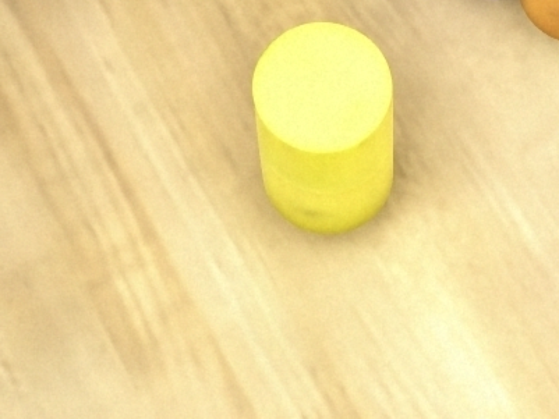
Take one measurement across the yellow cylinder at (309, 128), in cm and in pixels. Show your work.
Physical size ≈ 3.7 cm
Edge pixels: (256, 128), (392, 128)
Size in pixels = 392 - 256 = 136 px
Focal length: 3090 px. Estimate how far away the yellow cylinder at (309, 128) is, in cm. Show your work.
Depth = focal length · physical size / size in pixels = 3090 · 3.7 / 136 = 84.1 cm
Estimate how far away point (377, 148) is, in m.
0.850
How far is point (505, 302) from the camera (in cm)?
89.6
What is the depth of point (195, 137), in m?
0.913
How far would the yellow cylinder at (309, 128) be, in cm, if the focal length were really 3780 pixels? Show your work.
Depth = focal length · physical size / size in pixels = 3780 · 3.7 / 136 = 102.8 cm
